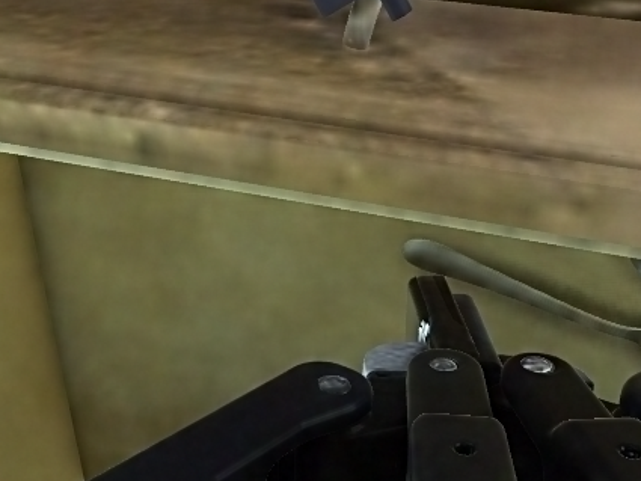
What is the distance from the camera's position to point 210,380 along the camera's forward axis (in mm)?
409

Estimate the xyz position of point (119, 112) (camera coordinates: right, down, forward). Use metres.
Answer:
(-0.055, -0.035, 0.225)

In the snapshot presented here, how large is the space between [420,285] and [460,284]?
175 mm

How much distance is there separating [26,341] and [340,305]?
0.525 feet

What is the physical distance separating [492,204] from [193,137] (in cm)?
8.0

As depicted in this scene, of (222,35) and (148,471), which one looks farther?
(222,35)

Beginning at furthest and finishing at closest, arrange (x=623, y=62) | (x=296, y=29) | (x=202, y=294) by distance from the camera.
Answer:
(x=202, y=294)
(x=296, y=29)
(x=623, y=62)

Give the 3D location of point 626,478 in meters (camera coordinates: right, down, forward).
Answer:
(0.034, 0.027, 0.091)

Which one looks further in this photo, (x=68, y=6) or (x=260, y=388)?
(x=68, y=6)

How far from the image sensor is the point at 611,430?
0.10m

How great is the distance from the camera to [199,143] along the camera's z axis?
0.727 feet

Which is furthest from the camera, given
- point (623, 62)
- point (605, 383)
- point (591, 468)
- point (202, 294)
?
point (202, 294)

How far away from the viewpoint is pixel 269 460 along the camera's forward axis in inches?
4.39

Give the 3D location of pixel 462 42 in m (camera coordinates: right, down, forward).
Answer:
(0.045, -0.063, 0.268)

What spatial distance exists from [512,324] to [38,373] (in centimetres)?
23.9

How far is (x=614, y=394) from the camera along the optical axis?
0.34 meters

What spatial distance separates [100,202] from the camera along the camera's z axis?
1.220 feet

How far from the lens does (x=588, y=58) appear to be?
10.16 inches

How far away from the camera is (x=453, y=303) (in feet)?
0.52

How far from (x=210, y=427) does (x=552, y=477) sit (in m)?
0.05

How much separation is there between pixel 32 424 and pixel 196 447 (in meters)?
0.34

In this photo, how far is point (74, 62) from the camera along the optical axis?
0.24 m

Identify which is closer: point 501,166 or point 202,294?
point 501,166
